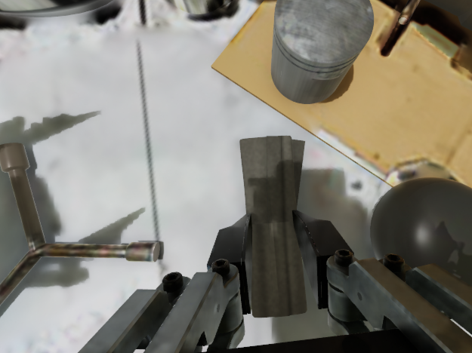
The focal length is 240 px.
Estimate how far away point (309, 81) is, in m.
0.14
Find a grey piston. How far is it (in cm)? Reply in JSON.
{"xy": [343, 13], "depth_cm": 12.3}
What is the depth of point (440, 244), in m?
0.13
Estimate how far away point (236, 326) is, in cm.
6.9
